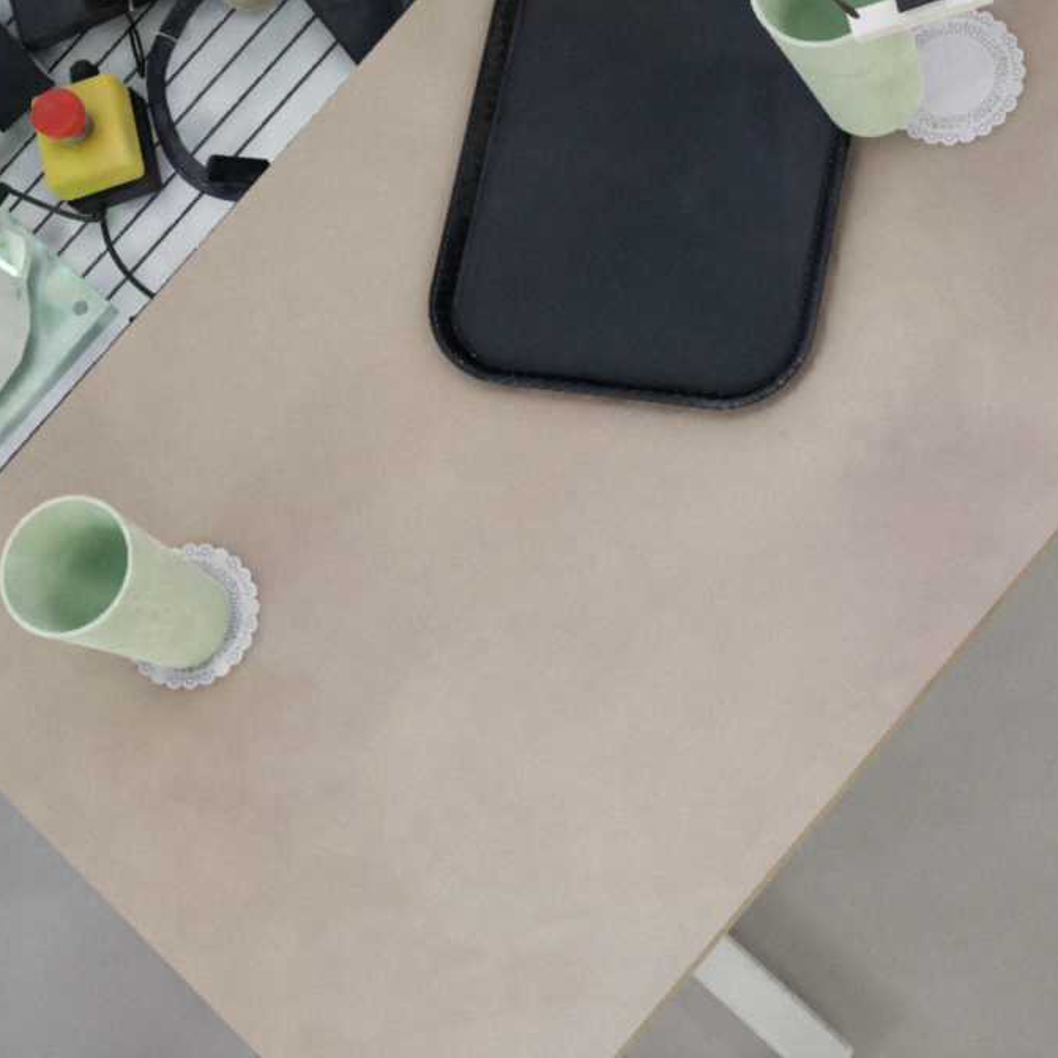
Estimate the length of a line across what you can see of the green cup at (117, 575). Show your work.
Real span ≈ 8.3 cm
Edge pixels: (100, 649), (131, 522)
Apparent span = √((131 − 100)² + (649 − 522)²) = 131 px
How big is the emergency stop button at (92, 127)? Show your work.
Real span ≈ 11.7 cm
Edge pixels: (76, 61), (111, 207)
Apparent span = √((111 − 76)² + (207 − 61)²) = 150 px
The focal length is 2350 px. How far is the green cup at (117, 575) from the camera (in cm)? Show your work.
Depth = focal length × real span ÷ apparent span = 2350 × 8.3 ÷ 131 = 148.9 cm
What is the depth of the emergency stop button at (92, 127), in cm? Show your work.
Depth = focal length × real span ÷ apparent span = 2350 × 11.7 ÷ 150 = 183.3 cm
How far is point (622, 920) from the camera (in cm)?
145.5
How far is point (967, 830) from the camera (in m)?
2.328
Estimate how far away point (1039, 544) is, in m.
1.461
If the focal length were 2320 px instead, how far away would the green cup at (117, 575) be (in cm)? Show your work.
Depth = focal length × real span ÷ apparent span = 2320 × 8.3 ÷ 131 = 147.0 cm
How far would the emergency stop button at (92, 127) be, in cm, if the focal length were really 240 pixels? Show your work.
Depth = focal length × real span ÷ apparent span = 240 × 11.7 ÷ 150 = 18.7 cm
